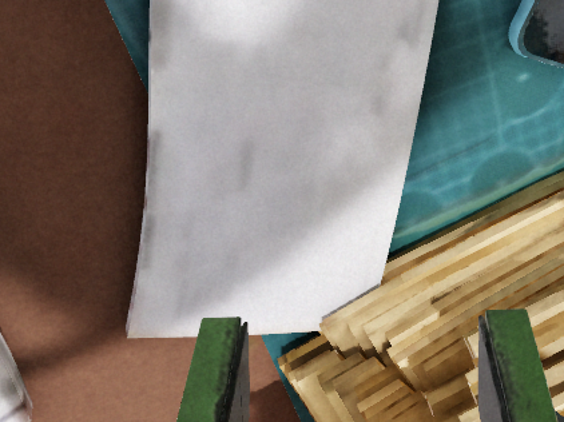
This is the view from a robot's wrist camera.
The straight-line distance between the gripper tips and pixel 354,72 is 204 mm.
